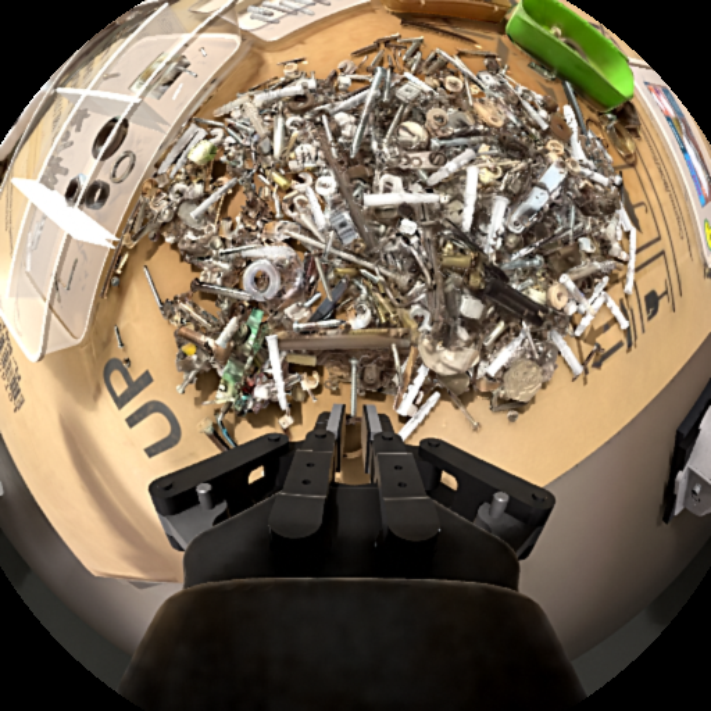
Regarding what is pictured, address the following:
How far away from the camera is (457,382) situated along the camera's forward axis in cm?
14.7

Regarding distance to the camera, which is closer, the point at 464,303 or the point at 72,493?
the point at 464,303

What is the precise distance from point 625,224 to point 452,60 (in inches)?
7.20

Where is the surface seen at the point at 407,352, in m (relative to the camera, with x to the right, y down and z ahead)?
(0.028, -0.002, 0.149)

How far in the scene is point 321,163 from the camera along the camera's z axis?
5.47 inches

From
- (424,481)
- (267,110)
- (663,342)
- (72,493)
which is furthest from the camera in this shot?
(72,493)

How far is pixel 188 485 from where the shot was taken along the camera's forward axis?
0.229 feet

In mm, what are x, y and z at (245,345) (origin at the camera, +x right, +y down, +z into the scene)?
(-57, -5, 140)

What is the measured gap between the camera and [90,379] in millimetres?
161

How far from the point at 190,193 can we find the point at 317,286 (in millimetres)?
101

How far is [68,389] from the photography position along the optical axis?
0.17 meters

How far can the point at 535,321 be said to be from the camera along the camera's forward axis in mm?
135

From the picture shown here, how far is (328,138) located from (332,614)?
0.599 ft

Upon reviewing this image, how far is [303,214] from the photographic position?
5.55 inches

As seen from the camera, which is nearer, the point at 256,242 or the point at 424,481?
the point at 424,481

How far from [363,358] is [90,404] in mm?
235

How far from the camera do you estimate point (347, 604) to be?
0.02 metres
